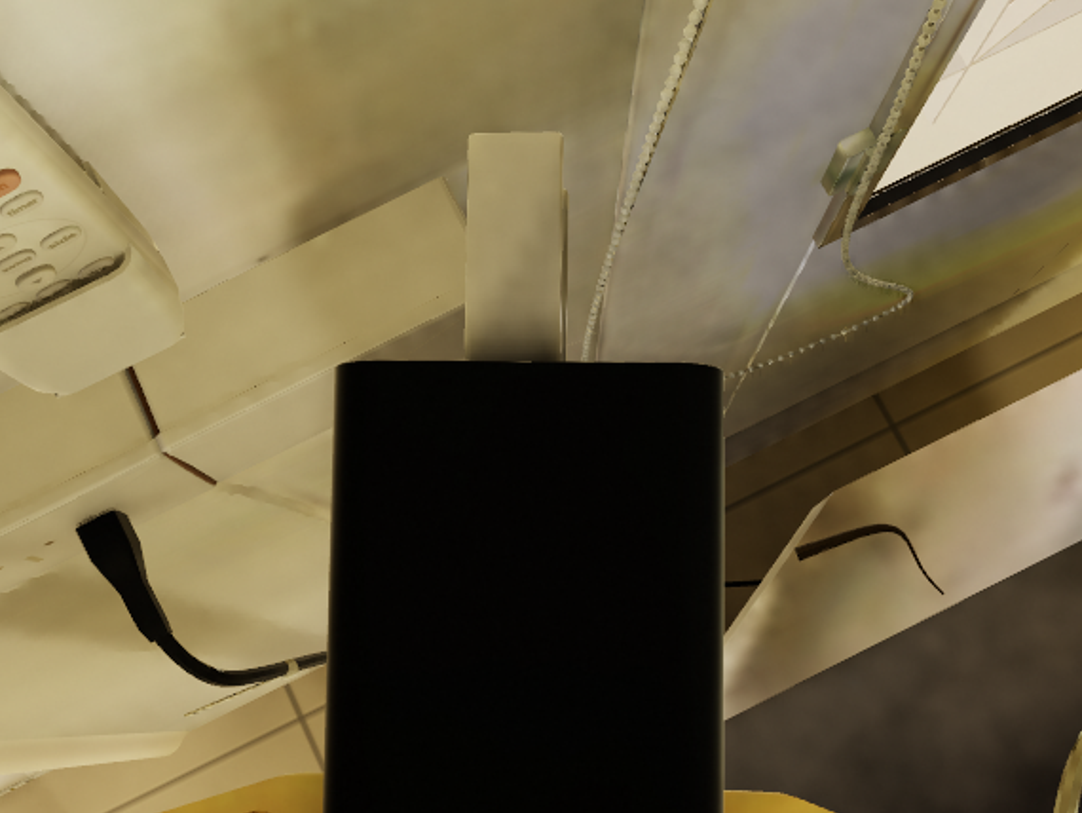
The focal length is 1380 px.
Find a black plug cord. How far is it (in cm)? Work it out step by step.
Location: (116, 538)
Opposite edges: (98, 516), (157, 635)
Size in pixels = √((157 - 98)² + (635 - 516)²) = 133 px
Physical size ≈ 4.6 cm
Distance from the camera = focal length × physical size / size in pixels = 1380 × 4.6 / 133 = 47.7 cm
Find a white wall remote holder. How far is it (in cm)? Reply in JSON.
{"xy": [101, 310], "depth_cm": 36.3}
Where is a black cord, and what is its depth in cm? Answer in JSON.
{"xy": [183, 661], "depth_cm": 48.8}
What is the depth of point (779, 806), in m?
0.087
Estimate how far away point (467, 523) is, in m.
0.077
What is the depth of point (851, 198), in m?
0.699
